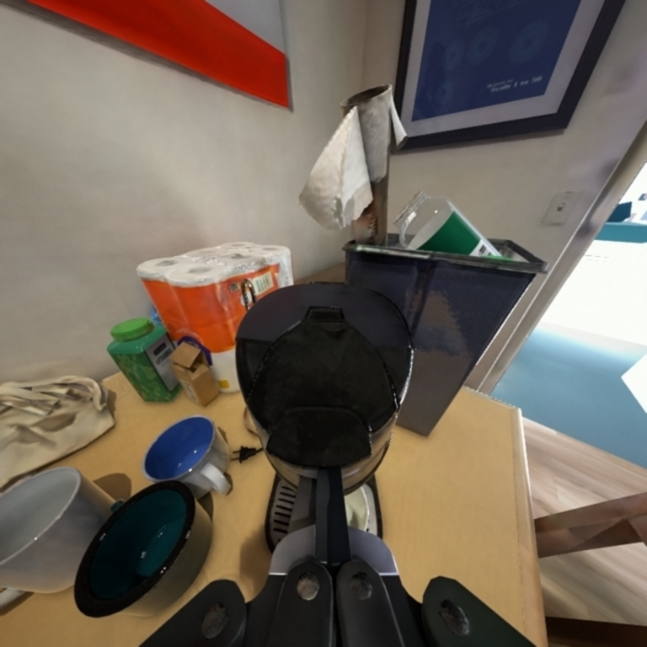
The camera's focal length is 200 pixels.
The camera sees the paper towel tube at (x=350, y=167) at a depth of 17.8cm.
The dark green mug at (x=149, y=562) measures 12.9cm across.
The distance of the small cardboard box at (x=184, y=364) from the dark green mug at (x=149, y=562) is about 28.1cm.
Of the dark green mug at (x=149, y=562) and the coffee machine at (x=324, y=382), the more remote from the camera is the dark green mug.
